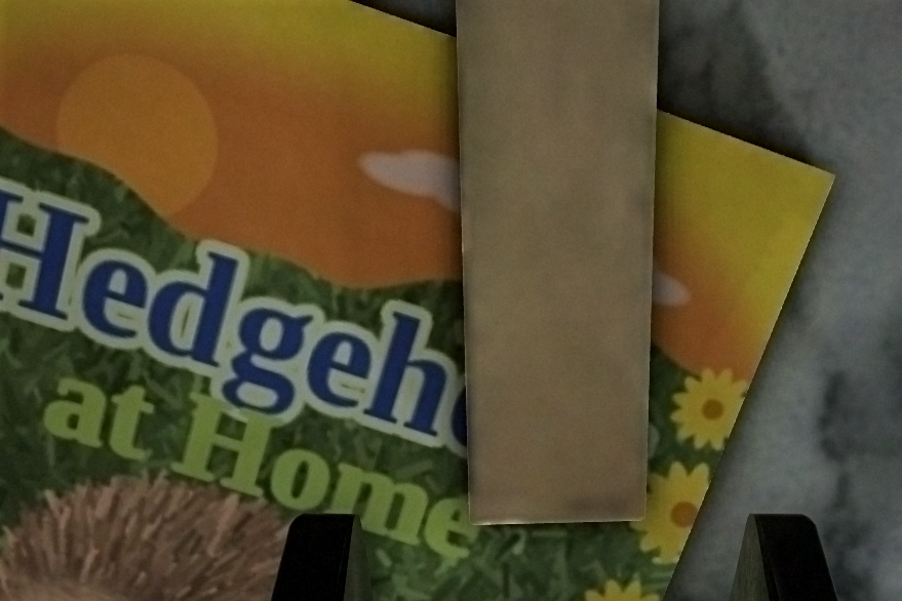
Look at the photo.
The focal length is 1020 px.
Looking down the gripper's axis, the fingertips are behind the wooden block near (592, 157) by 39 millimetres.
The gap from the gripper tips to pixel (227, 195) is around 70 millimetres.
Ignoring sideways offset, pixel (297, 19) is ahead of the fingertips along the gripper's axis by 61 millimetres.
